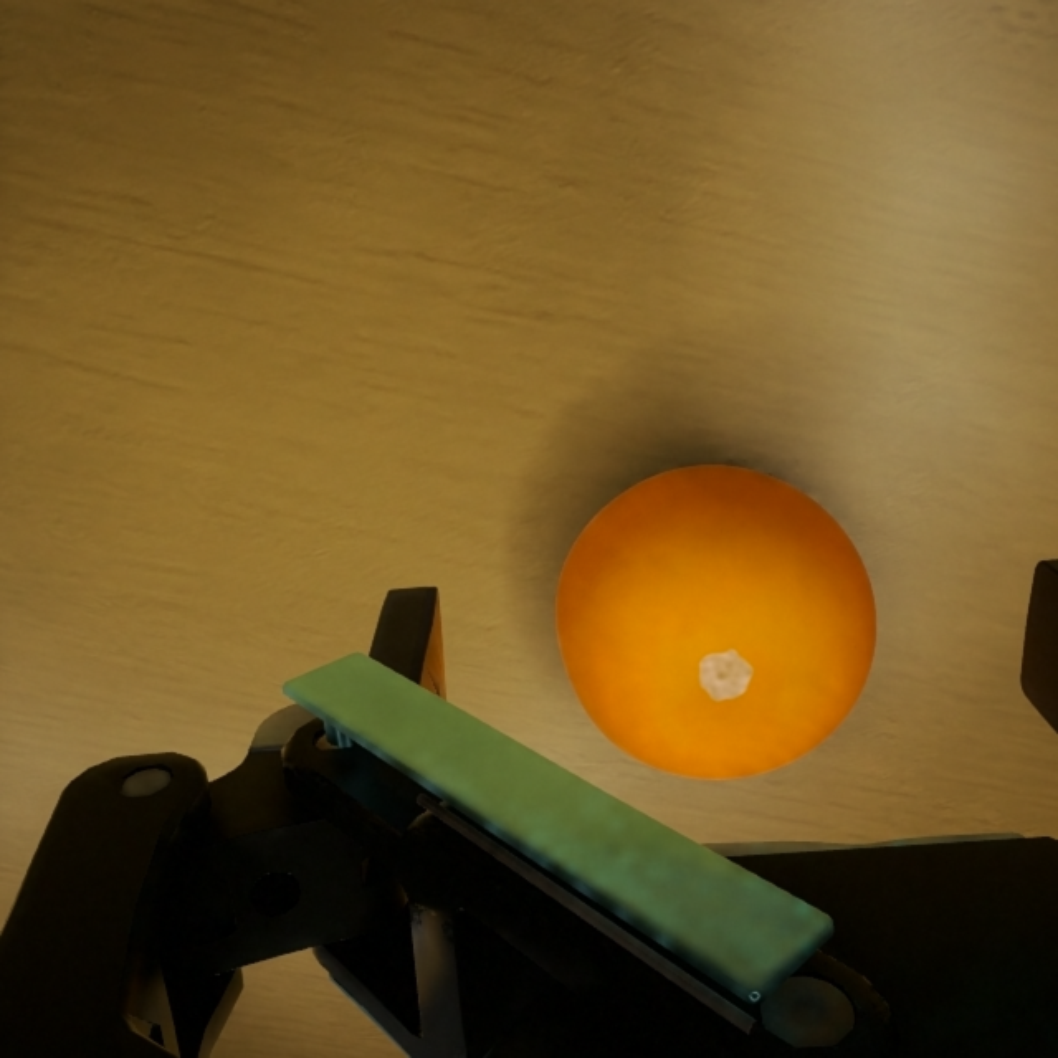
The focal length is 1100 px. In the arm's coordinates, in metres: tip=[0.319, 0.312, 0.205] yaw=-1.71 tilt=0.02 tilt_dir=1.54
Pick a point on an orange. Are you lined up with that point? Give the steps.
Orange: at (703, 587)
Spot straight below the gripper: (647, 408)
Gap right in the picture ≈ 0.008 m
Gap up in the picture ≈ -0.025 m
Picture right, in the arm's axes = (cos(yaw), sin(yaw)) = (cos(-1.71), sin(-1.71)) = (-0.139, -0.990)
Picture up, in the arm's axes = (-sin(yaw), cos(yaw)) = (0.990, -0.139)
Move = gap right · picture right + gap up · picture up = 0.008 · (-0.139, -0.990) + (-0.025) · (0.990, -0.139) = (-0.026, -0.004) m
New position = tip + move = (0.319, 0.312) + (-0.026, -0.004) = (0.293, 0.308) m
Distance to move = √((-0.026)² + (-0.004)²) = 0.026 m
Lined up (within 0.02 m)? 0.026 ≥ 0.02, so no
